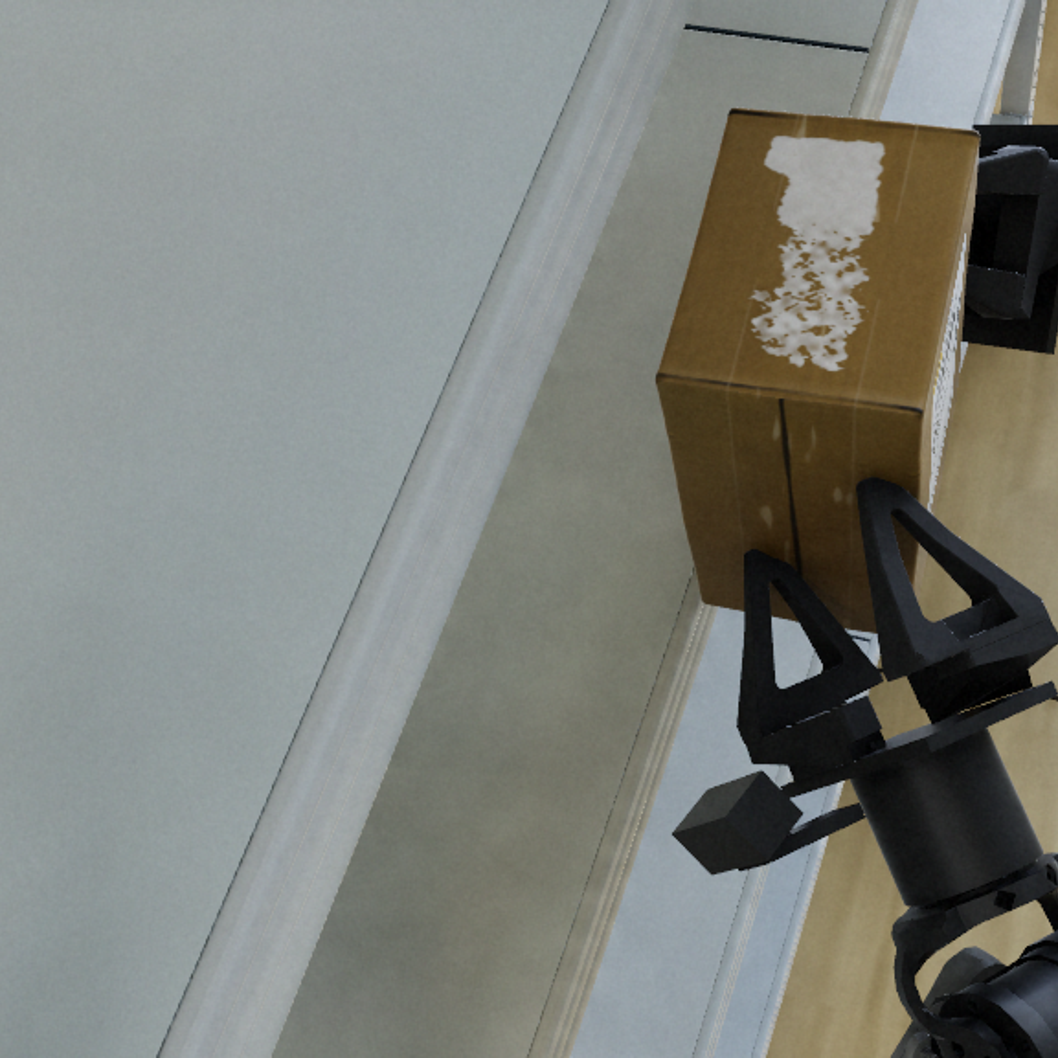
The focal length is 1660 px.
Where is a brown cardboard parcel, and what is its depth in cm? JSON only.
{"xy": [803, 261], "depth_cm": 62.0}
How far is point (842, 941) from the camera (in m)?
1.97
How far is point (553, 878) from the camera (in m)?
0.76
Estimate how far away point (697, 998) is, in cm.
119.4
